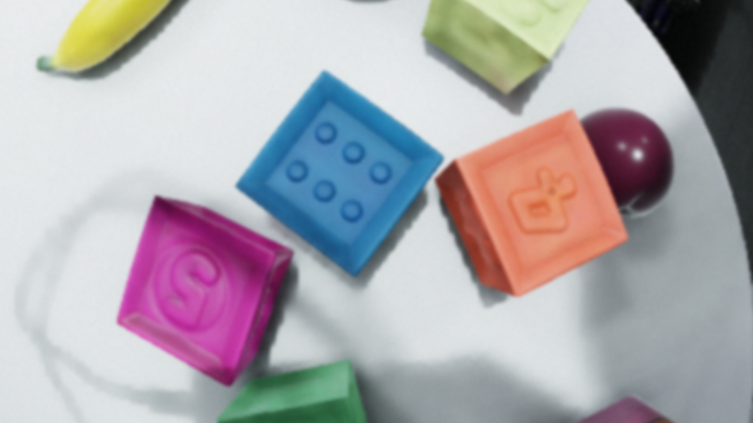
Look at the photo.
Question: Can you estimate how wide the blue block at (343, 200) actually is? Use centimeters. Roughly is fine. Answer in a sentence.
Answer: The physical width of the blue block at (343, 200) comes out to 5 cm.

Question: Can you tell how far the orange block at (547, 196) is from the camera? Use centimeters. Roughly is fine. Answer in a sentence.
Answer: Looking through the camera, the orange block at (547, 196) is about 16 cm away.

